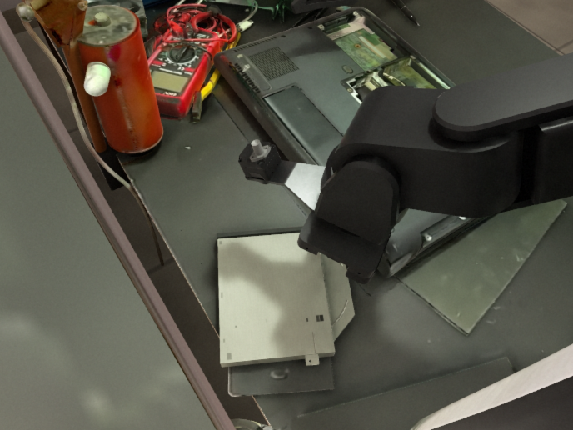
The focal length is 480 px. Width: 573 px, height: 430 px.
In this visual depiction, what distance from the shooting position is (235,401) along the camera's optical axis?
3.739ft

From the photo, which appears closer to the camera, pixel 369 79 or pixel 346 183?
pixel 346 183

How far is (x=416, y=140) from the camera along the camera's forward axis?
280mm

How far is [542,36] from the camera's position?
190.2cm

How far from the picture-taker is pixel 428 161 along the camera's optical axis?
0.918ft

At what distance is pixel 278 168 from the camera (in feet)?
1.338

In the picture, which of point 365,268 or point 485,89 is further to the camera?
point 365,268

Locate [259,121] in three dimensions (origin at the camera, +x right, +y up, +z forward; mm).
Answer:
(-33, 114, 583)

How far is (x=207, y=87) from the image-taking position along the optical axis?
0.622 m

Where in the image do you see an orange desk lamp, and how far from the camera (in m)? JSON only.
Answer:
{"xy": [49, 9], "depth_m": 0.399}

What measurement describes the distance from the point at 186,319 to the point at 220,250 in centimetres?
81.4

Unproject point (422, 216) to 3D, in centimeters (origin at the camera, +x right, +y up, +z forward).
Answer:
(13.8, -0.1, 48.5)

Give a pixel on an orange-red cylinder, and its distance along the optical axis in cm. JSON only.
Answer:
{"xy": [137, 121], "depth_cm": 51.6}

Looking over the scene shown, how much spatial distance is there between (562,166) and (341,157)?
0.129m

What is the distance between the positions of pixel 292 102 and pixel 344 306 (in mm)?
250

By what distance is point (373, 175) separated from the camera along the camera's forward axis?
11.69 inches

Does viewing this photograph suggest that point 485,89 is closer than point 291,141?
Yes

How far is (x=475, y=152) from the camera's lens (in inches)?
10.25

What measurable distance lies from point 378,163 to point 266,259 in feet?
0.712

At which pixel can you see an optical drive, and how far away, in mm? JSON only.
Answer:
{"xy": [296, 302], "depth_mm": 458}
